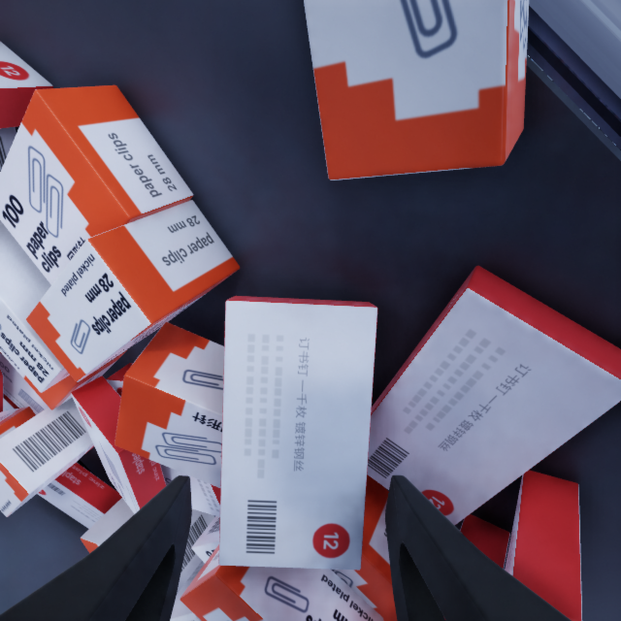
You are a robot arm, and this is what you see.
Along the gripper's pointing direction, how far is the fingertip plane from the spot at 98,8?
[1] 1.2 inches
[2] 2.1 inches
2
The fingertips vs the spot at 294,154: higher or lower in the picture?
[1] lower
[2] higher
1
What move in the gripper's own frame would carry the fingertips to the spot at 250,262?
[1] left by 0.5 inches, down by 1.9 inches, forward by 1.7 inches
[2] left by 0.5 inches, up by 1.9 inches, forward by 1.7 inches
2
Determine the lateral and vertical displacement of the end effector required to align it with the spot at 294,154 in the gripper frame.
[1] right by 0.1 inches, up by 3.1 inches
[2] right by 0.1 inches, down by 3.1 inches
1
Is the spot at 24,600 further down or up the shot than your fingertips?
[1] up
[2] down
2
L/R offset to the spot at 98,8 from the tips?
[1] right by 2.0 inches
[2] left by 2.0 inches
2
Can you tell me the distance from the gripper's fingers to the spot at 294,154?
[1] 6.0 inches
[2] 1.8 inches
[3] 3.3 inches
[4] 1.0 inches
3
